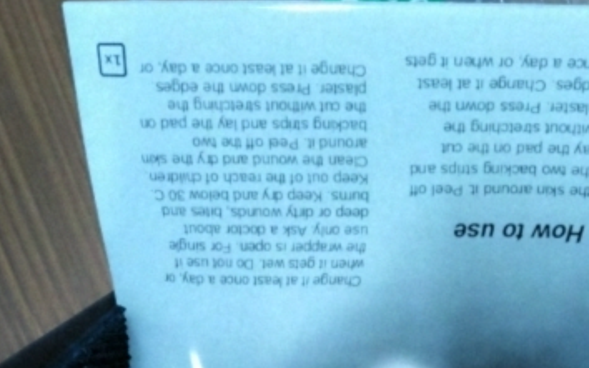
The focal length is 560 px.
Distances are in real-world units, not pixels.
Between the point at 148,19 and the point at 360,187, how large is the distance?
3.3 cm

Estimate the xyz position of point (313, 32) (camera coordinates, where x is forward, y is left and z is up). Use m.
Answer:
(0.068, -0.003, 0.018)

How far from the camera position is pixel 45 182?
12.49 inches

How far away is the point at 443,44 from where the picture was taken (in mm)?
65

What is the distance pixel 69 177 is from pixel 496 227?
27.9 centimetres

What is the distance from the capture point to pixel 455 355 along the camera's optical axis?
76mm

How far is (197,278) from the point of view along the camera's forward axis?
7.9cm

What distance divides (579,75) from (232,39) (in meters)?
0.043

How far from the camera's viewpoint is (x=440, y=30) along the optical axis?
0.065 metres

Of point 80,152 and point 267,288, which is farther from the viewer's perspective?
point 80,152

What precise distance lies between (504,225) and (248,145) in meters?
0.035

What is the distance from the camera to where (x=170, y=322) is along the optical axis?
0.270 feet

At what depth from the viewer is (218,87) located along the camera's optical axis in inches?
2.84

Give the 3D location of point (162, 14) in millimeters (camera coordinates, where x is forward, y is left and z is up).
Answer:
(71, 15, 21)

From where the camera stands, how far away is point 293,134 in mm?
72

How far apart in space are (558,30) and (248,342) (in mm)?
57

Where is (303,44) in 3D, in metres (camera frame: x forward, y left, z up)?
(0.068, -0.001, 0.017)

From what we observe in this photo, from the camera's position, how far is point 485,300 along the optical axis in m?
0.073

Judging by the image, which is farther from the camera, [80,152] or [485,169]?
[80,152]
